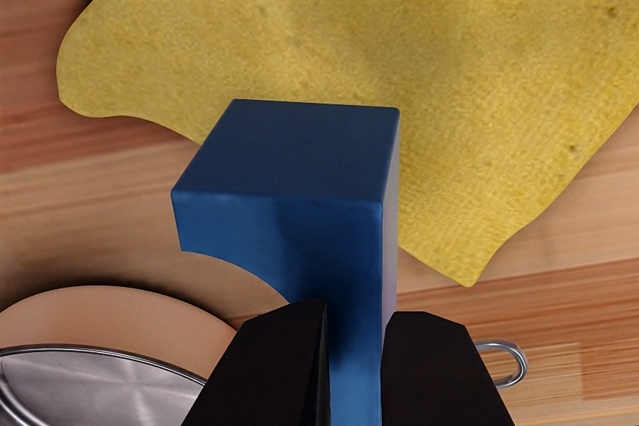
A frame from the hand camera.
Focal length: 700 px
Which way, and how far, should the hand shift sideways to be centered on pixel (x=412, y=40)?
right 1.0 cm
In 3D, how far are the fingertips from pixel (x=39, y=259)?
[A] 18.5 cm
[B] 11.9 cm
B
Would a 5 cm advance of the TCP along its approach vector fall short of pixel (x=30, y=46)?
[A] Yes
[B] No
A
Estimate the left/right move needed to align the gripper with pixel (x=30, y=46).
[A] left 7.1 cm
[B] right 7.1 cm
A
